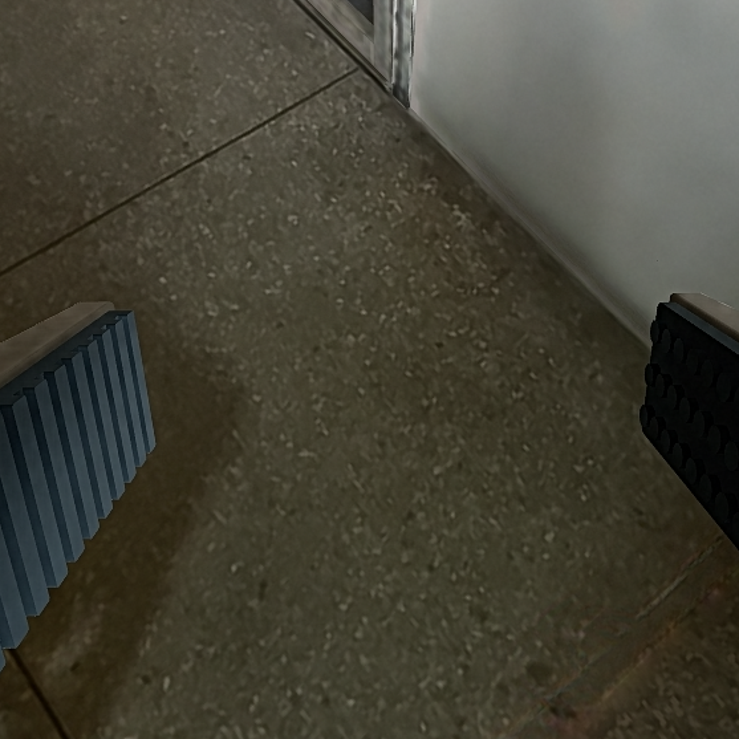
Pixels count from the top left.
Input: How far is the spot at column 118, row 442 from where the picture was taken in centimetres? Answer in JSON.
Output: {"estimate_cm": 8.7}
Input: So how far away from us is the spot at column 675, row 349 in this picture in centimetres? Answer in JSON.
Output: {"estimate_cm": 8.3}
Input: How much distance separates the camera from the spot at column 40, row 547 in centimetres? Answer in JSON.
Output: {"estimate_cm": 6.7}
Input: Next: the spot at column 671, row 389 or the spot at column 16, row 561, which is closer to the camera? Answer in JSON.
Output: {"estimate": "spot at column 16, row 561"}
